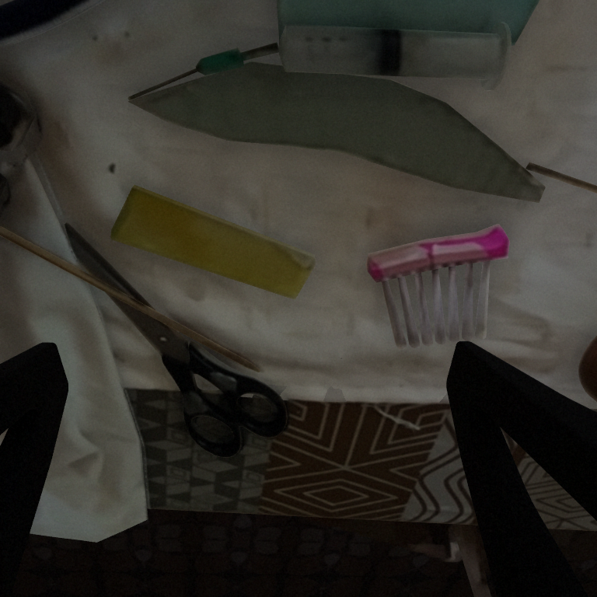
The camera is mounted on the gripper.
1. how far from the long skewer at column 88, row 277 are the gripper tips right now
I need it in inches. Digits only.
6.0
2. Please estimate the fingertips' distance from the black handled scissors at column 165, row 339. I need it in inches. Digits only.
6.7
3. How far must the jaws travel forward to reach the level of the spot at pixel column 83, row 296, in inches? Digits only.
5.0
